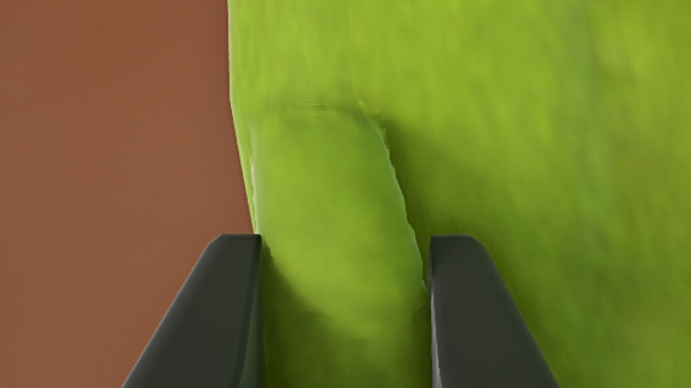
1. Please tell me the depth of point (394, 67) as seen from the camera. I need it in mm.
The depth of point (394, 67) is 108 mm.
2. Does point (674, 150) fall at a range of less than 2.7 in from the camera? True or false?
false
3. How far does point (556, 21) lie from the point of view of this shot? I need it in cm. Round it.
In camera coordinates, point (556, 21) has a depth of 11 cm.
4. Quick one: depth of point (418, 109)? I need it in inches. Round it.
Seen from the camera, point (418, 109) lies at a depth of 4 in.
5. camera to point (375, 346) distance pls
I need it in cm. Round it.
In this image, the depth of point (375, 346) is roughly 10 cm.
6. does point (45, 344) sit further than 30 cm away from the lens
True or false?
false
